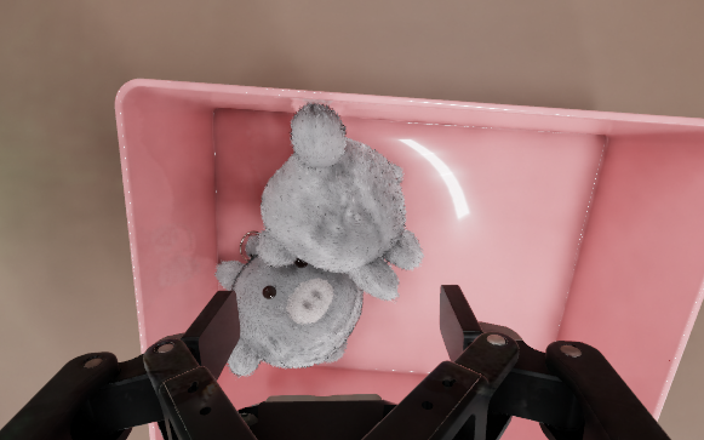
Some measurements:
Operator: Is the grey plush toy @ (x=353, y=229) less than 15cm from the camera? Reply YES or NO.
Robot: NO
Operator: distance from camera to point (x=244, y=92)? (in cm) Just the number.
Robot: 18.3
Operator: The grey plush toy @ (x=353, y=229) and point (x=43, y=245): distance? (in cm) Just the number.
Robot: 28.3
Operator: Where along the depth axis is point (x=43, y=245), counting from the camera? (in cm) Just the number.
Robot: 31.5
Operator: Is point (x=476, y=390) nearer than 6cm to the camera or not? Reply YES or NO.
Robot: NO
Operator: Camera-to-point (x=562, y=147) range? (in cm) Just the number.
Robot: 28.3
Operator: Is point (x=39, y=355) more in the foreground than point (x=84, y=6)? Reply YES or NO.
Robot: NO
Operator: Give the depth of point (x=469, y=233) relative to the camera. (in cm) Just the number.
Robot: 30.0
